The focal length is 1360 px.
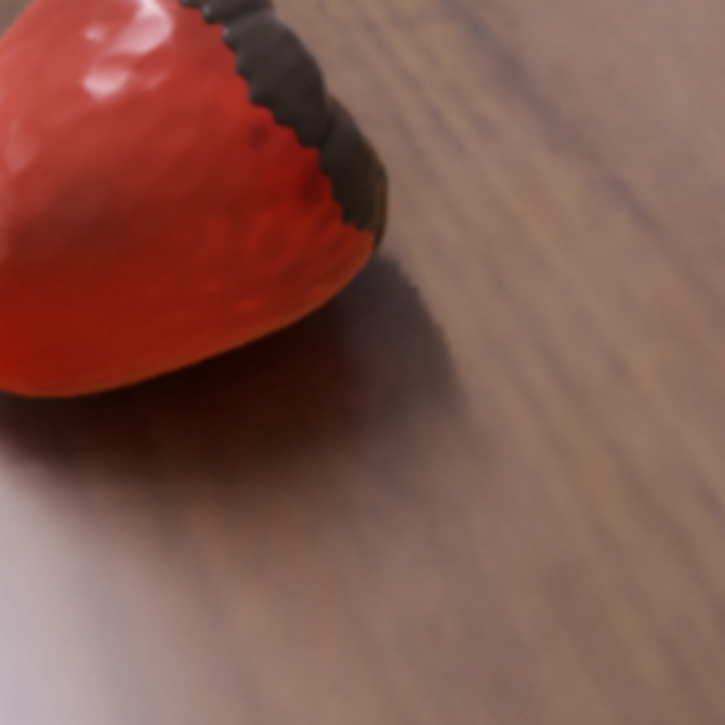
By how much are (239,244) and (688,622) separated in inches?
2.02

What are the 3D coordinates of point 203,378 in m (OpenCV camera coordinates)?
(-0.017, 0.002, 0.141)

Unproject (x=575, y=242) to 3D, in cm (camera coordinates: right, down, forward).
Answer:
(2.4, -1.3, 15.4)

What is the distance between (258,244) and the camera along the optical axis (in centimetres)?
12.0

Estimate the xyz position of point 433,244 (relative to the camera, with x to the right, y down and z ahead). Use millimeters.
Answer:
(8, -13, 154)

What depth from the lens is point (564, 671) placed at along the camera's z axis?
0.383 ft

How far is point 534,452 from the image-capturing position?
133 mm

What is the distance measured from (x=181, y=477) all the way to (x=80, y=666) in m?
0.022

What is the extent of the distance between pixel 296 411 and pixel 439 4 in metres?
0.075

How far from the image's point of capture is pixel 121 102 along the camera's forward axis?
113 mm

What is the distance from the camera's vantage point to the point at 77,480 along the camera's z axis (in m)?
0.132

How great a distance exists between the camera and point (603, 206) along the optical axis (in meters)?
0.158

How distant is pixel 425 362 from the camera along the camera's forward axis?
14.2cm

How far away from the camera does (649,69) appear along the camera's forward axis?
0.577 feet

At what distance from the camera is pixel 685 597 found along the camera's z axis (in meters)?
0.122
